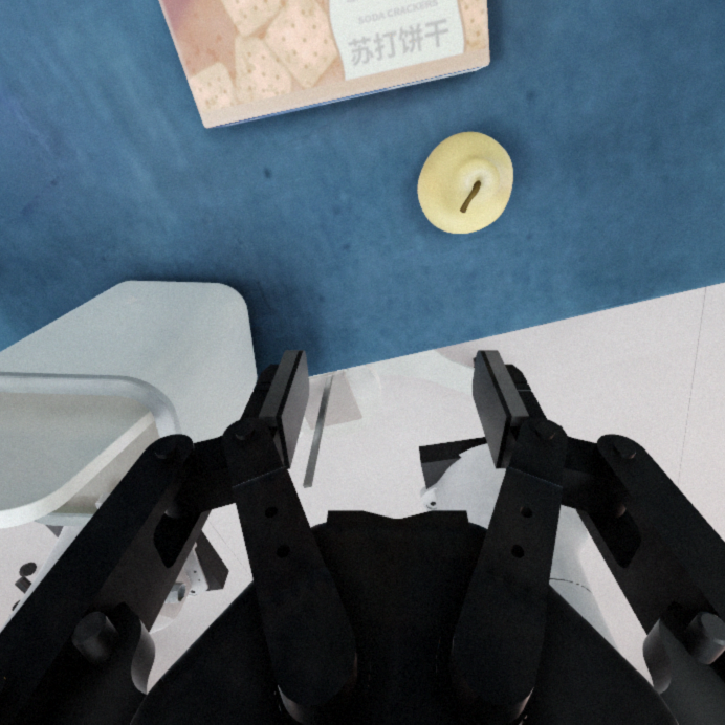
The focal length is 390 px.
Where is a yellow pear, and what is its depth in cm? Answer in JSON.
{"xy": [448, 195], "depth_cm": 26.2}
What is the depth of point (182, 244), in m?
0.357
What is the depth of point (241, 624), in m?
0.068
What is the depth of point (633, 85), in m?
0.296
